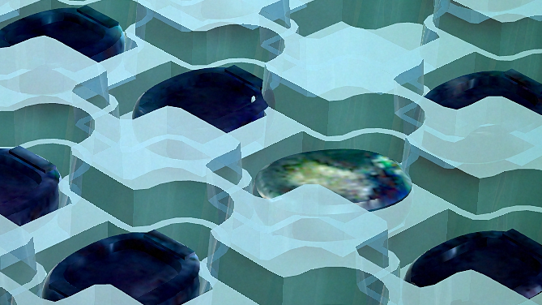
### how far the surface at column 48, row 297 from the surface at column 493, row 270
84 mm

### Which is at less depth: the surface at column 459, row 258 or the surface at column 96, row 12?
The surface at column 459, row 258

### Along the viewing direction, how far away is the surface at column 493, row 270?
474 mm

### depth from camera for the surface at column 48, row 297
461 mm

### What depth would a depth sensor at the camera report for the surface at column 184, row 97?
528 mm

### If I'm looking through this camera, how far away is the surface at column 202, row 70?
535 mm

